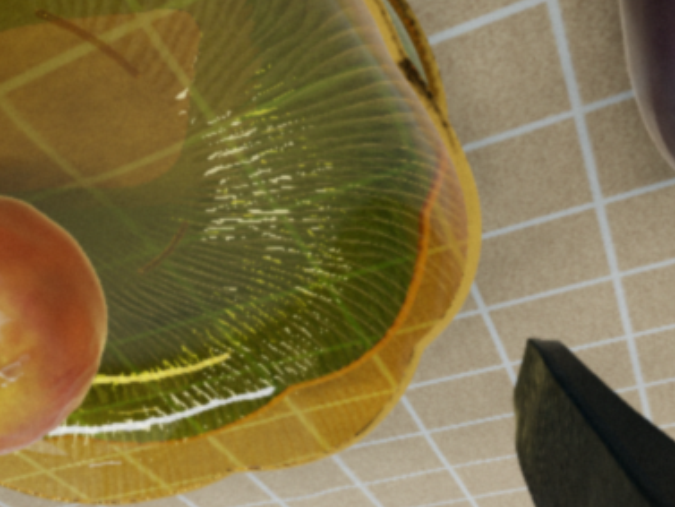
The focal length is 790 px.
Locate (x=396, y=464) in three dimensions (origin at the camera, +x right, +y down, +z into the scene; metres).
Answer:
(0.029, 0.105, 0.388)

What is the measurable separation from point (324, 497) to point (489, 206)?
219 mm

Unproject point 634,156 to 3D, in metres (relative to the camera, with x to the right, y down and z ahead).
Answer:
(0.089, -0.028, 0.246)

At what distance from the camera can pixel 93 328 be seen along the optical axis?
0.699 ft

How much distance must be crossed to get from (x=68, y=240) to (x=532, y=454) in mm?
139

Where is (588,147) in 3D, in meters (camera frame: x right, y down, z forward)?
(0.074, -0.031, 0.243)

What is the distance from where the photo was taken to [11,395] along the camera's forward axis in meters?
0.192

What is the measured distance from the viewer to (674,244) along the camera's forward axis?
275 mm

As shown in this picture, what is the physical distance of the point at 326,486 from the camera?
0.405 m

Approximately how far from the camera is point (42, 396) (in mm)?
197

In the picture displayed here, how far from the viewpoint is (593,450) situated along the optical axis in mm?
116

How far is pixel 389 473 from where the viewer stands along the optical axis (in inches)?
15.54

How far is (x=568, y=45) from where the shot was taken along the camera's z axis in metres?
0.217

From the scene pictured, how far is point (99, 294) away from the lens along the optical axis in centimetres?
22.3

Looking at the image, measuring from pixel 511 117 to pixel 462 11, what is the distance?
38mm

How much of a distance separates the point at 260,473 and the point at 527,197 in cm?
21.2
